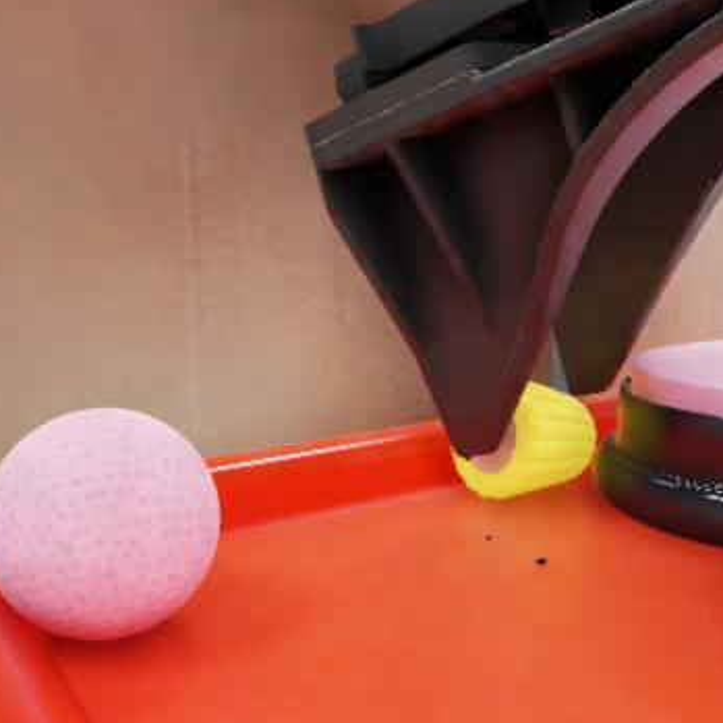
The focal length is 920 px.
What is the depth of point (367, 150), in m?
0.196
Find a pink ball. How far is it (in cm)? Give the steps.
Pixel: (81, 514)
Edge pixels: (100, 408), (100, 639)
Size in pixels = 639 - 408 = 231 px
Real size ≈ 3.8 cm
Distance from the camera = focal length · real size / size in pixels = 920 · 3.8 / 231 = 15.1 cm
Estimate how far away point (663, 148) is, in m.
0.237
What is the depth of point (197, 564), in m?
0.156
